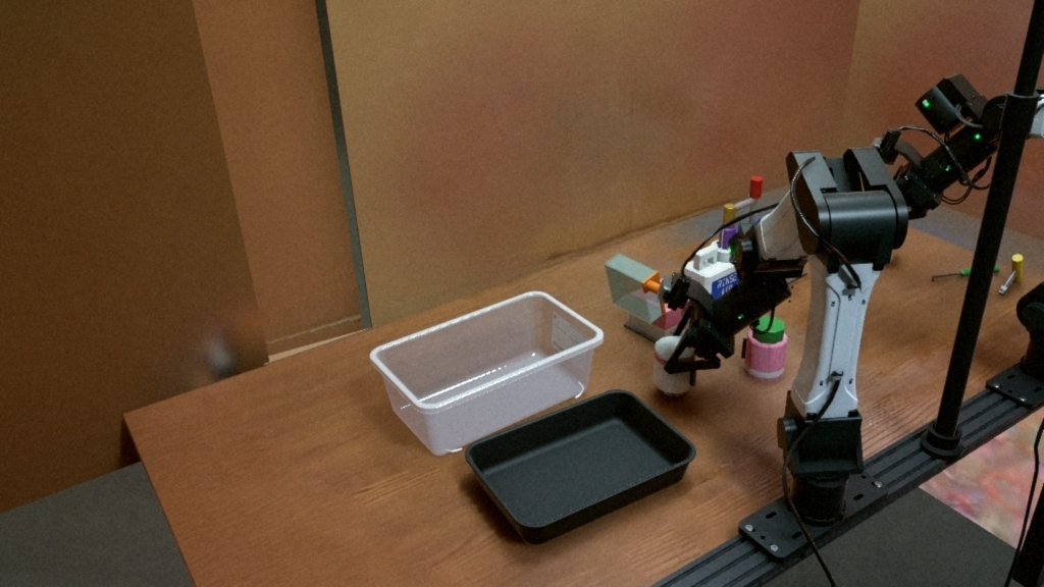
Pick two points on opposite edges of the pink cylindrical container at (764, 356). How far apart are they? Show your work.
Real size ≈ 6.6 cm
Edge pixels: (741, 354), (784, 358)
Size in the image = √((784 − 741)² + (358 − 354)²) = 43 px
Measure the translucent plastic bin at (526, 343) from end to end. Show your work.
Real size ≈ 32.6 cm
Edge pixels: (392, 408), (600, 330)
Size in the image = √((600 − 392)² + (408 − 330)²) = 222 px
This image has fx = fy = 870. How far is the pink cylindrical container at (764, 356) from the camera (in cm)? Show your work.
Depth = focal length × real size / size in the image = 870 × 6.6 / 43 = 133.5 cm
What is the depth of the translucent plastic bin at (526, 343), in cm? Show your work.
Depth = focal length × real size / size in the image = 870 × 32.6 / 222 = 127.8 cm
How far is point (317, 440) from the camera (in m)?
1.254
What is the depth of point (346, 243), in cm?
147.3
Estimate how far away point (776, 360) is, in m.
1.323
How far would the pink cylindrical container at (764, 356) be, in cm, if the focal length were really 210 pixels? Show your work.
Depth = focal length × real size / size in the image = 210 × 6.6 / 43 = 32.2 cm
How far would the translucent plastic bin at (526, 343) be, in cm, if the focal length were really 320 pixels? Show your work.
Depth = focal length × real size / size in the image = 320 × 32.6 / 222 = 47.0 cm
